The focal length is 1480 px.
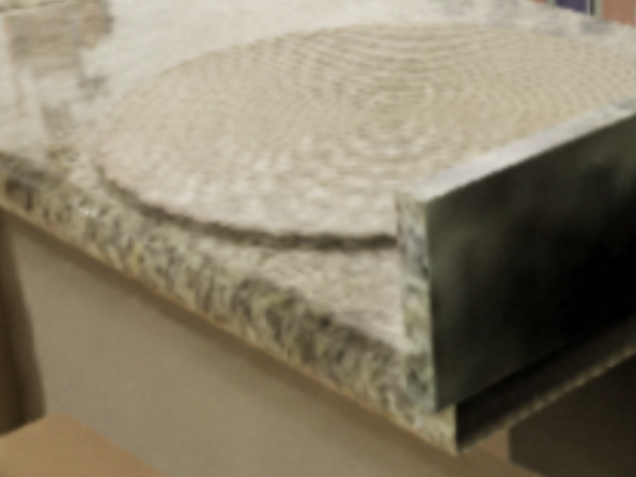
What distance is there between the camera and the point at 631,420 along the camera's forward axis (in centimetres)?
81.1

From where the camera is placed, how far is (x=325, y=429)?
141.7cm

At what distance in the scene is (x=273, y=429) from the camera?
1493 mm

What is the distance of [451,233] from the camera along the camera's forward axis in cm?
64.8

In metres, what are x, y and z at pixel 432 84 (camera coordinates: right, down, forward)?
(0.080, -0.109, 1.045)

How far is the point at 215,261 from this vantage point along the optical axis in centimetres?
82.9

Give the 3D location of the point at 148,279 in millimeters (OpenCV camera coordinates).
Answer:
(-93, 23, 868)

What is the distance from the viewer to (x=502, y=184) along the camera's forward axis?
660 millimetres

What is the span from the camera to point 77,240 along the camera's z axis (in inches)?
36.25

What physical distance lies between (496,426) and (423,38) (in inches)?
19.59

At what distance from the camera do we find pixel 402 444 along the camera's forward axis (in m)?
1.324

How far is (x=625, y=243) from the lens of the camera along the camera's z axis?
2.399 feet

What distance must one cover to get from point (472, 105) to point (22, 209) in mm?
293

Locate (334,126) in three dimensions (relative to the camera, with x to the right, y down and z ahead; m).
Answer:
(0.011, -0.073, 0.983)
